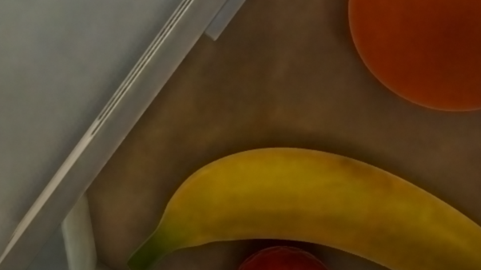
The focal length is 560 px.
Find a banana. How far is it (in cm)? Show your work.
Pixel: (442, 247)
Opposite edges: (164, 210), (472, 221)
Apparent size = √((472 − 164)² + (221 − 210)²) = 308 px
True size ≈ 12.4 cm
Depth = focal length × true size ÷ apparent size = 560 × 12.4 ÷ 308 = 22.5 cm
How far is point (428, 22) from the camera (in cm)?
17.7
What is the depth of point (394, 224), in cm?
21.4
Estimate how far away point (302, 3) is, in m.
0.238
